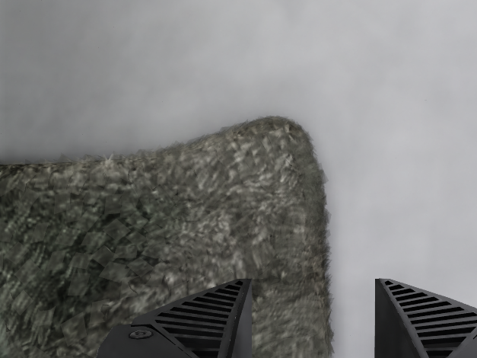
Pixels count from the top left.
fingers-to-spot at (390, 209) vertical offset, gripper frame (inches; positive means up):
+1.1
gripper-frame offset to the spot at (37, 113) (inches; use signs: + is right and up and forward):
-3.9, +2.5, +1.7
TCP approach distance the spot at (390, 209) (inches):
1.7
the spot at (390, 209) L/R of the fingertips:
right
